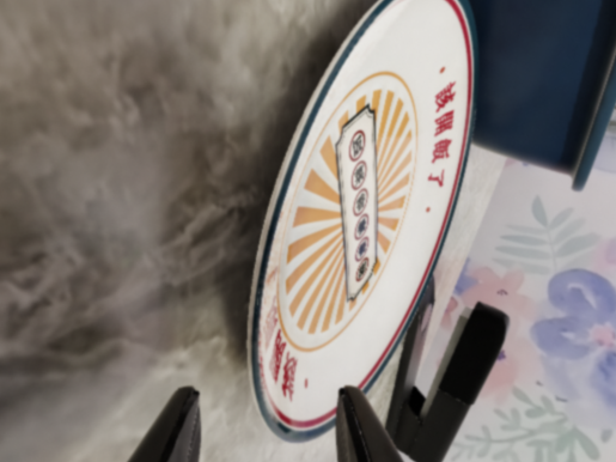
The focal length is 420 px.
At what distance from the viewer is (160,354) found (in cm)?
11.0

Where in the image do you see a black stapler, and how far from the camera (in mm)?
(421, 441), 354 mm

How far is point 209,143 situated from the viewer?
0.317ft

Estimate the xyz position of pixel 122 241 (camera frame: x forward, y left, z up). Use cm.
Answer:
(8.6, 3.9, -0.1)

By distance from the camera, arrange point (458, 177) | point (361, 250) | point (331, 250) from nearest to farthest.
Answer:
point (331, 250), point (361, 250), point (458, 177)

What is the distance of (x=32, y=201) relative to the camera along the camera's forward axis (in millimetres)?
68

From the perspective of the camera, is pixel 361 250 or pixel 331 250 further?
pixel 361 250

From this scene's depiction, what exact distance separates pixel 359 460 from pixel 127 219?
6.2cm

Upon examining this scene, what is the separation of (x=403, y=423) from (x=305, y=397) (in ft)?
0.749

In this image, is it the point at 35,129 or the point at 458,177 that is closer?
the point at 35,129

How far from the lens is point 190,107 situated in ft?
0.289

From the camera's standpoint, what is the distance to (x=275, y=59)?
10.5cm

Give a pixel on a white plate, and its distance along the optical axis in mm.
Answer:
(341, 311), 188 mm

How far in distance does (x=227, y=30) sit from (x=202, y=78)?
13 millimetres

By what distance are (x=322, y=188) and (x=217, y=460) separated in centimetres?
9.9

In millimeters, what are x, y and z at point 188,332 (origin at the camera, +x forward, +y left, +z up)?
(116, 33, -26)

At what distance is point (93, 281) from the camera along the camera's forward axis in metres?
0.084

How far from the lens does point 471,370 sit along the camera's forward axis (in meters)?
0.308

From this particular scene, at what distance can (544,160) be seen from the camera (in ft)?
0.734
